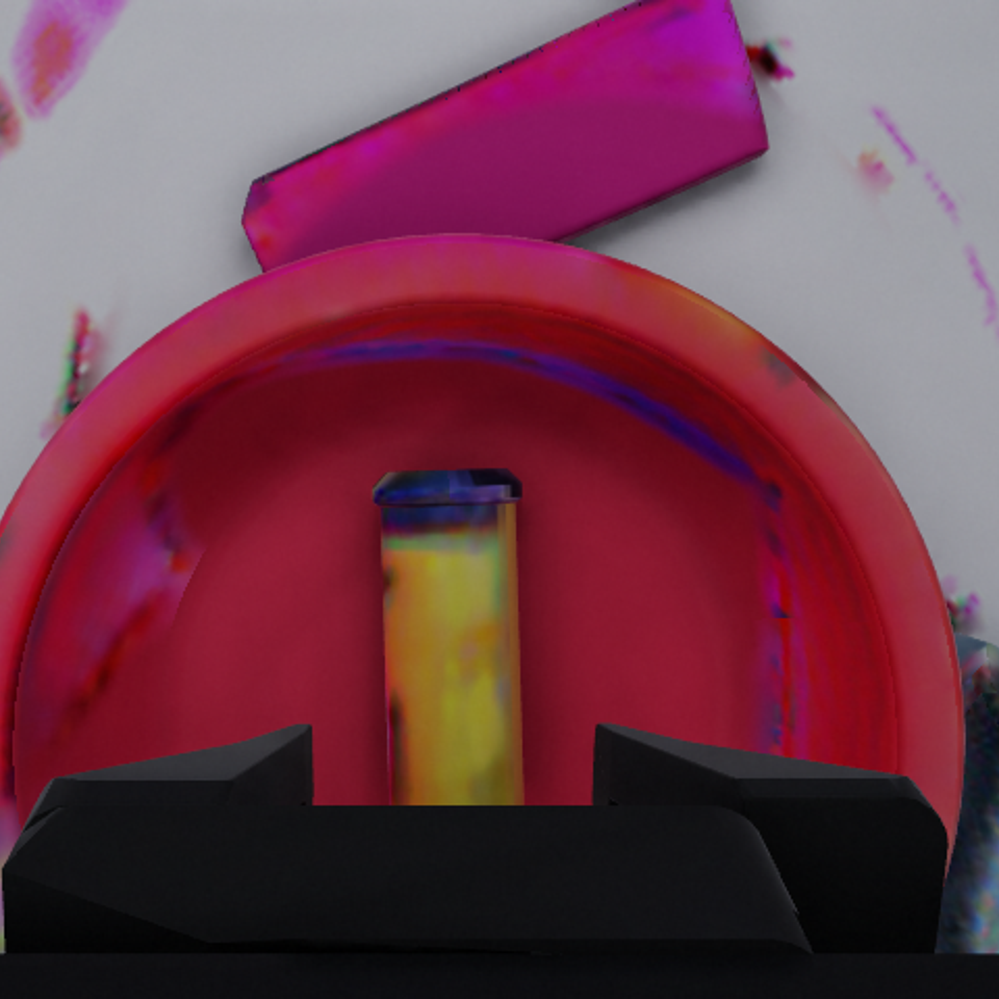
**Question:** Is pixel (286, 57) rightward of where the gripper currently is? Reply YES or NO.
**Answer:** NO

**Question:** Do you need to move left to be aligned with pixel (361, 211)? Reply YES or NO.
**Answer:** YES

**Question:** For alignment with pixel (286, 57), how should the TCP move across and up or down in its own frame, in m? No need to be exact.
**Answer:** Left by 0.03 m; up by 0.11 m

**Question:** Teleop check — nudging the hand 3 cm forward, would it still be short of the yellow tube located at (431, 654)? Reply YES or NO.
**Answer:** YES

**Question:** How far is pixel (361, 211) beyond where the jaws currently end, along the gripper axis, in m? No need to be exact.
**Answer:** Roughly 0.10 m

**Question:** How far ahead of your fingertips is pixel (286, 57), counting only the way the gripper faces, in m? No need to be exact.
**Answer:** Roughly 0.12 m

